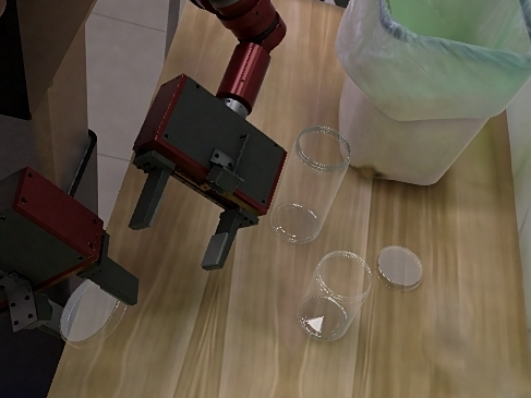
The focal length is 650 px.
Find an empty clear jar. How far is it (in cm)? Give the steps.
Position in the image: (333, 297)
Edges: (308, 283), (359, 309)
Size in pixels = sqrt((359 - 308)**2 + (309 - 283)**2) = 57 px
Actual size ~ 6.6 cm
Distance from the camera = focal length * actual size / size in pixels = 650 * 6.6 / 57 = 75.3 cm
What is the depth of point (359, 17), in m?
0.830
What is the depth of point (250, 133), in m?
0.701
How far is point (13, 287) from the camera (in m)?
0.546
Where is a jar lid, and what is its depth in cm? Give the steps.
Position in the image: (396, 274)
Edges: (376, 256), (421, 279)
Size in pixels = sqrt((421 - 376)**2 + (279 - 256)**2) = 51 px
Actual size ~ 6.9 cm
Distance from the camera = focal length * actual size / size in pixels = 650 * 6.9 / 51 = 87.9 cm
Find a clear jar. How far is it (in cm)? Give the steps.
Position in the image: (315, 154)
Edges: (283, 176), (336, 194)
Size in pixels = sqrt((336 - 283)**2 + (194 - 176)**2) = 56 px
Actual size ~ 7.0 cm
Distance from the camera = focal length * actual size / size in pixels = 650 * 7.0 / 56 = 81.2 cm
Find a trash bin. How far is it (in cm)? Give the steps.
Position in the image: (408, 62)
Edges: (334, 45), (519, 90)
Size in pixels = sqrt((519 - 334)**2 + (90 - 45)**2) = 190 px
Actual size ~ 24.5 cm
Distance from the camera = focal length * actual size / size in pixels = 650 * 24.5 / 190 = 83.8 cm
